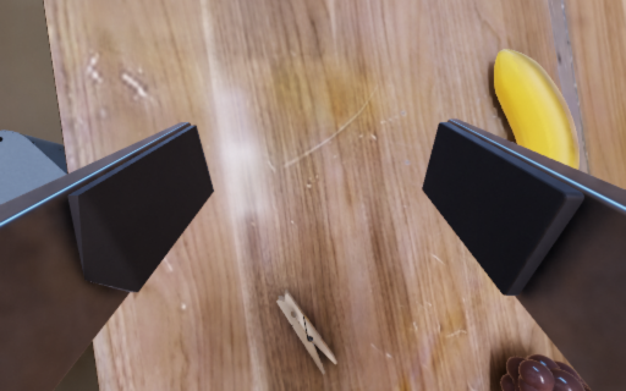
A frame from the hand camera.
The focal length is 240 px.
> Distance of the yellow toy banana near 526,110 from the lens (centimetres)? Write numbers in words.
Twenty-one centimetres
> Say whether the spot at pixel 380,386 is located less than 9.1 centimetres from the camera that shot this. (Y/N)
N
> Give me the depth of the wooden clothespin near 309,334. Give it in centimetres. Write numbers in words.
Nineteen centimetres
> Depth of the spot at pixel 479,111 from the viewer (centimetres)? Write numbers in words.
Twenty-three centimetres
